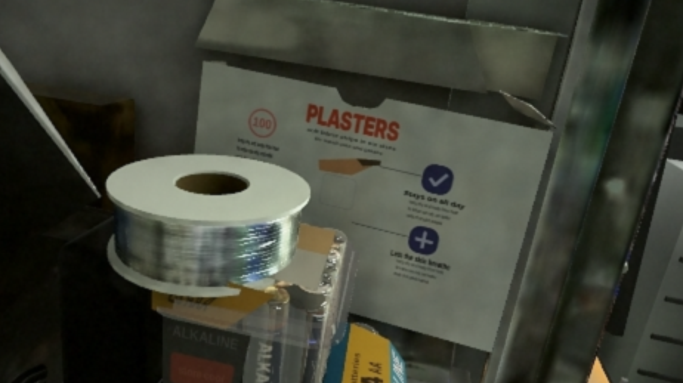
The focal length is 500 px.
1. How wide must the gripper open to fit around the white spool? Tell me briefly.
Something like 52 millimeters.
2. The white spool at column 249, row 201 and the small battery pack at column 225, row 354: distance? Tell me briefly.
My estimate is 43 millimeters.
